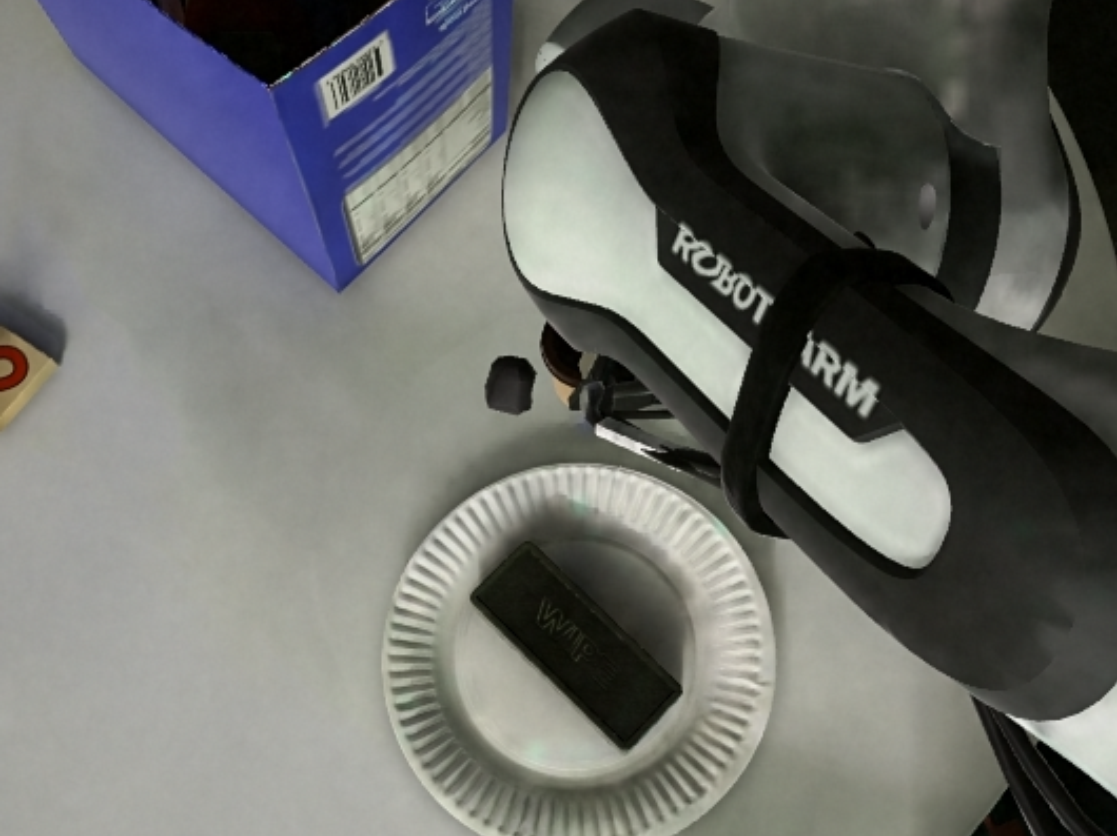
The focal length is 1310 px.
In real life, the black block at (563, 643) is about 12.6 cm long.
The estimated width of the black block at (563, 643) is 5.0 cm.
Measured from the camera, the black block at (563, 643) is 73.8 cm away.
